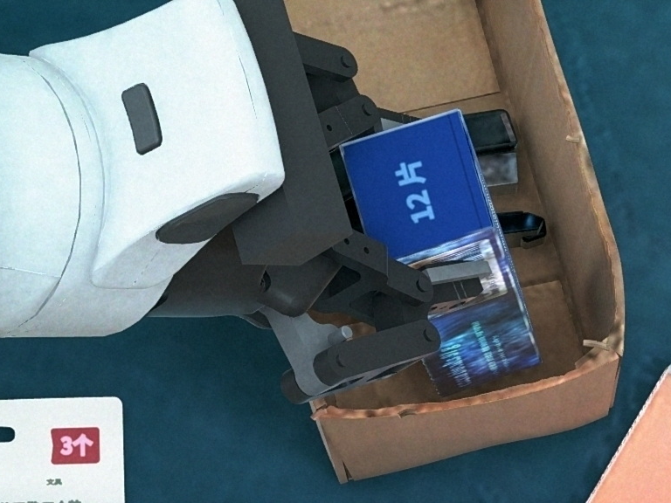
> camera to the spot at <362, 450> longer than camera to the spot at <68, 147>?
yes
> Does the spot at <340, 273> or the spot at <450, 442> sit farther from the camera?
the spot at <450, 442>
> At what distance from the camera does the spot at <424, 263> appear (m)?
1.07m
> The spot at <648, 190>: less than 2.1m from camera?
yes
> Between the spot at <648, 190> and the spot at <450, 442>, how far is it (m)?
0.16m
